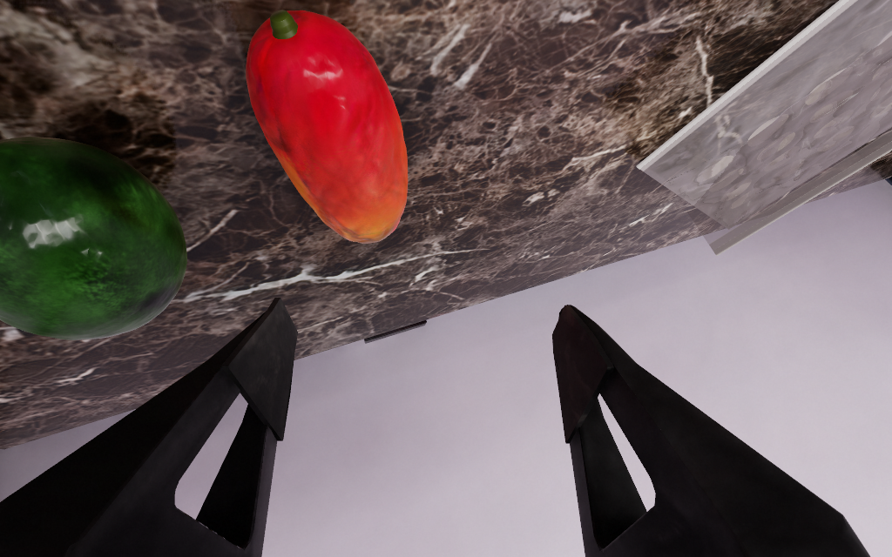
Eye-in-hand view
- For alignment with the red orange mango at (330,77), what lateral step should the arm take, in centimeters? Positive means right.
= -2.9
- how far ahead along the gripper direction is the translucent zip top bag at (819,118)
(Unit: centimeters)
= 19.1
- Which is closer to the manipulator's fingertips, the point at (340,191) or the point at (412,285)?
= point at (340,191)
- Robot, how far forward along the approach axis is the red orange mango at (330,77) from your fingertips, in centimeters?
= 4.5
